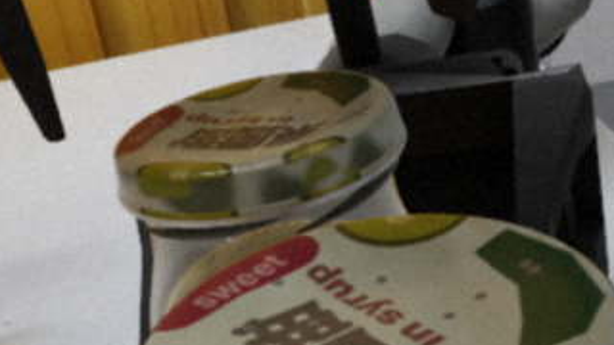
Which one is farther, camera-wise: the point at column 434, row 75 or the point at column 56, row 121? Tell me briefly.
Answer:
Looks like the point at column 434, row 75.
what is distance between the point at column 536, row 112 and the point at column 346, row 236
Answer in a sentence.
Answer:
It's about 5.3 inches.
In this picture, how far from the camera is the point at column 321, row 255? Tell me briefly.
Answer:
5.1 inches.
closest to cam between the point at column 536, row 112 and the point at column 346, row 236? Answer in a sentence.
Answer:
The point at column 346, row 236 sits closer.
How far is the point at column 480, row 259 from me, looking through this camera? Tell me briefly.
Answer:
Estimated at 4.8 inches.
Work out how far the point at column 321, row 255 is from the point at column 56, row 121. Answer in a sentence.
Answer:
The distance is about 2.5 inches.
